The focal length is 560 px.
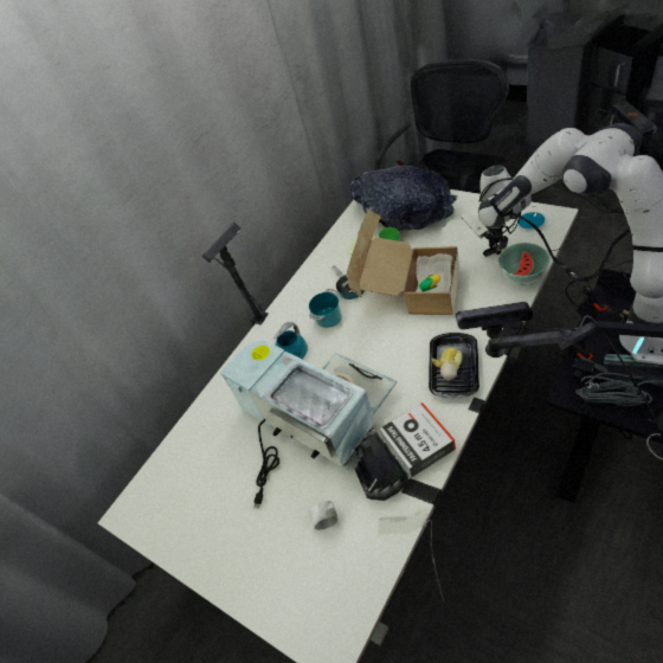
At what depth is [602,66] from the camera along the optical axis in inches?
126.92

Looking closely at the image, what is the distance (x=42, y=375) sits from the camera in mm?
1706

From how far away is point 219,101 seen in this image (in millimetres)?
2019

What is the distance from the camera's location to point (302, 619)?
1.429 meters

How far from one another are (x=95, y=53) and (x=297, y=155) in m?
1.055

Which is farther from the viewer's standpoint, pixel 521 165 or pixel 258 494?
pixel 521 165

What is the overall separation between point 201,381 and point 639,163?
69.12 inches

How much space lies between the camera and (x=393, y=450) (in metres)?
1.649

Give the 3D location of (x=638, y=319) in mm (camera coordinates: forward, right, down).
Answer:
(1642, 890, -36)

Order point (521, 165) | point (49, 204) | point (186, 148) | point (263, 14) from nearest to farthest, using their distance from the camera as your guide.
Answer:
1. point (49, 204)
2. point (186, 148)
3. point (263, 14)
4. point (521, 165)

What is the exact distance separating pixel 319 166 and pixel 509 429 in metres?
1.496

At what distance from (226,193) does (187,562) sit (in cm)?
134.8

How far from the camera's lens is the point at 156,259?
6.452 ft

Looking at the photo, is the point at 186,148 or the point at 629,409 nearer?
the point at 629,409

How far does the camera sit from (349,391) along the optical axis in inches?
63.00

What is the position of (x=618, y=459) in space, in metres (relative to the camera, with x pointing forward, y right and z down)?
(2.298, 1.168, 0.524)

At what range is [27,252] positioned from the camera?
1.573 meters
